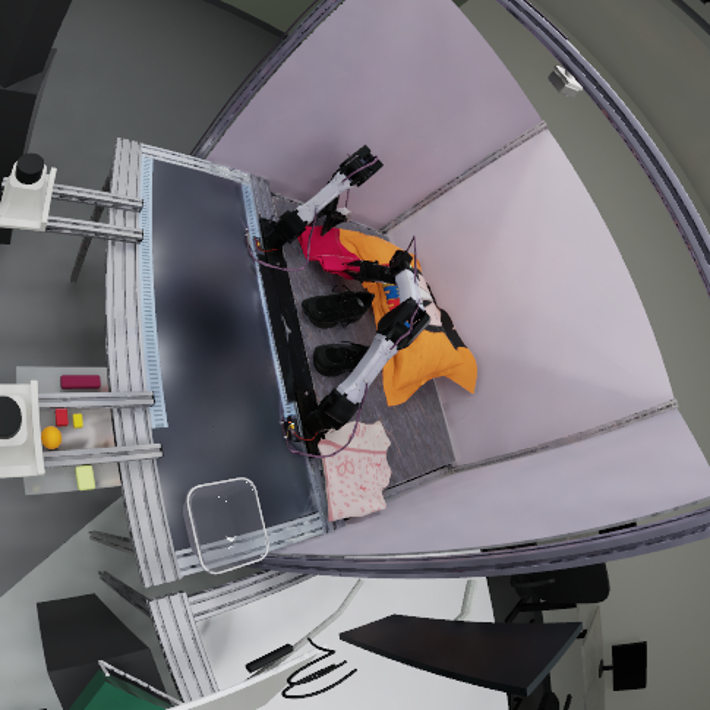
Find the depth of the black shoe at (324, 309). [centimetres]
~126.4 cm.
Depth of the clear tub at (220, 539) from the viewer, in centimetres?
~81.2 cm.
hey which is further back, point (240, 334) or point (596, 91)
Point (240, 334).
Depth reading at point (302, 516), in centimetres?
~99.9 cm.
